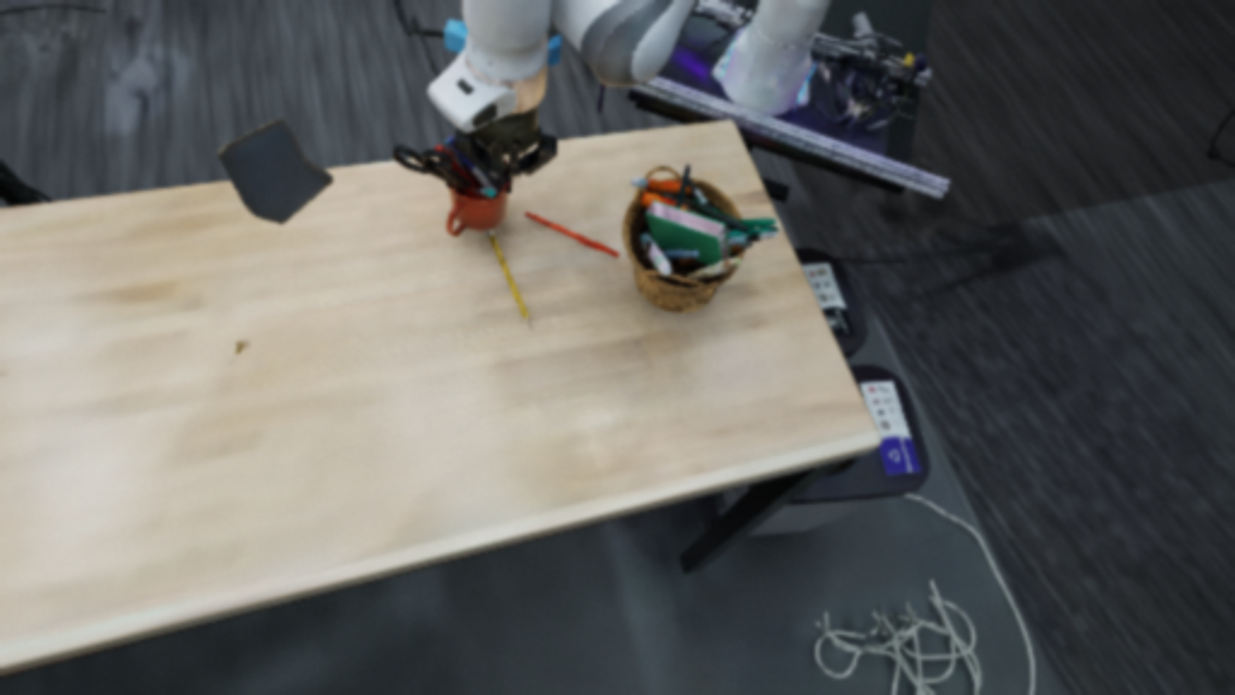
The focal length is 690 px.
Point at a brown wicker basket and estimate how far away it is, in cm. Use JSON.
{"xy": [666, 300], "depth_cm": 95.4}
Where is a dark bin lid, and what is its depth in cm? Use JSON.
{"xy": [864, 483], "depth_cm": 139.8}
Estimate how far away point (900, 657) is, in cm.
174.5
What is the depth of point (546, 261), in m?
1.00
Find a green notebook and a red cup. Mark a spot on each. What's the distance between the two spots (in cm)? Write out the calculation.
Green notebook: at (691, 232), depth ≈ 85.0 cm
Red cup: at (466, 213), depth ≈ 93.8 cm
Difference in the image plane ≈ 29.7 cm
Depth difference = 93.8 − 85.0 = 8.8 cm
Straight-line distance = √(difference in the image plane² + depth difference²) = √(29.7² + 8.8²) = 31.0 cm
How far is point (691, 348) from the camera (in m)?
0.96
